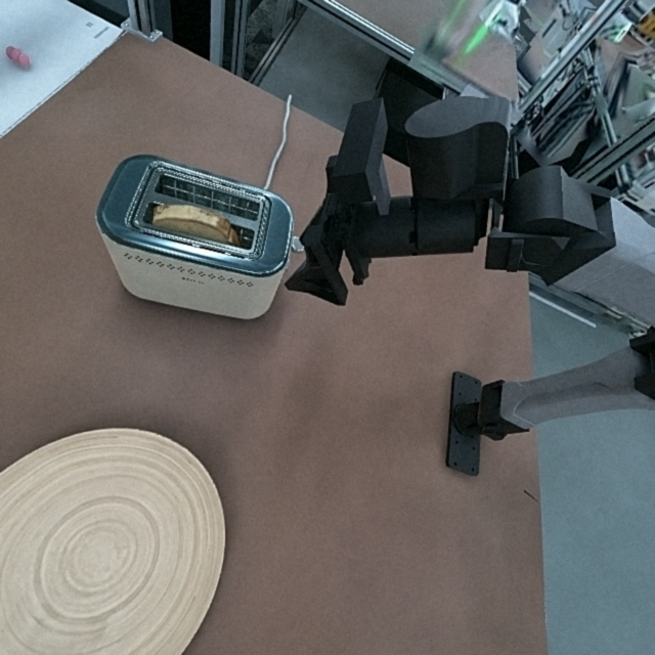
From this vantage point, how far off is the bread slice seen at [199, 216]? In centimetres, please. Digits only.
40.8

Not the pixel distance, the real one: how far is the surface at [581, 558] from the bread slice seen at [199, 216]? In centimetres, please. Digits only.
210.3

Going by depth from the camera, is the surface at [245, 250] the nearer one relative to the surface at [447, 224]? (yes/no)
No

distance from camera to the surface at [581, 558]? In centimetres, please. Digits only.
149.7

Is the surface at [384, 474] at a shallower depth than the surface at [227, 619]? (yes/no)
No

